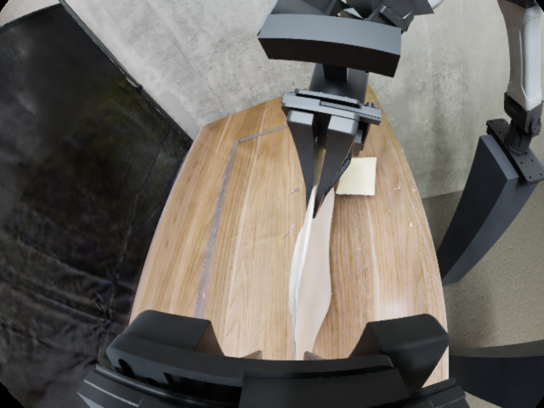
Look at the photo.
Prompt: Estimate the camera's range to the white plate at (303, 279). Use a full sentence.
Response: Measured from the camera, the white plate at (303, 279) is 9.3 inches away.

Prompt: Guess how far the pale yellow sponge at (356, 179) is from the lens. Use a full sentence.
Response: The camera is separated from the pale yellow sponge at (356, 179) by 17.6 inches.

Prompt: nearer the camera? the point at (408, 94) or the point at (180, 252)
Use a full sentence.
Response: Weighing the point at (408, 94) against the point at (180, 252) for camera distance, the nearer is the point at (180, 252).

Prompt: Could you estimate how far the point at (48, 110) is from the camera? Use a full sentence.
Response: The point at (48, 110) appears at a camera distance of 14.9 inches.

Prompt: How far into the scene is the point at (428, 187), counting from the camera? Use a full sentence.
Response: The camera is separated from the point at (428, 187) by 44.7 inches.

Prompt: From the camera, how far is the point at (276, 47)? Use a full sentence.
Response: The scene depth at the point at (276, 47) is 5.1 inches.

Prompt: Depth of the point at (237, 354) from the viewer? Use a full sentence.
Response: The picture puts the point at (237, 354) at a depth of 14.0 inches.

